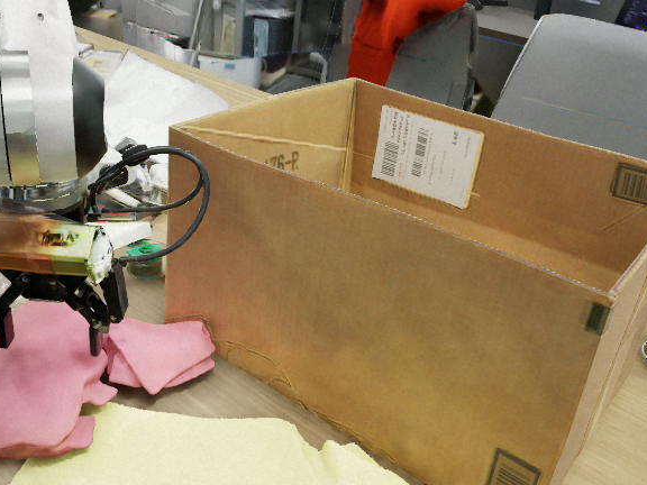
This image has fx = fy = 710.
The depth at the brown cardboard box @ 466,358 is 24.2 inches.
The z-distance from the camera to point 556,349 is 22.1 inches.
Judging by eye, point 137,194 is 45.6 inches from the camera.
